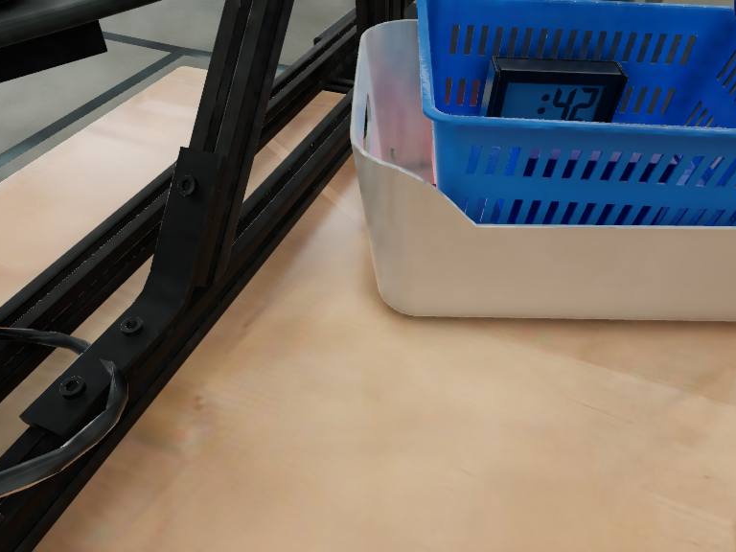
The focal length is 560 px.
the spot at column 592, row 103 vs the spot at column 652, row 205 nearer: the spot at column 652, row 205
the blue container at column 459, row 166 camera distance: 20 centimeters
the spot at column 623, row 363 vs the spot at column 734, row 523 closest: the spot at column 734, row 523
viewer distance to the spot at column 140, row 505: 19 centimeters
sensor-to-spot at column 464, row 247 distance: 21 centimeters
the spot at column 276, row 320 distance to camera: 25 centimeters
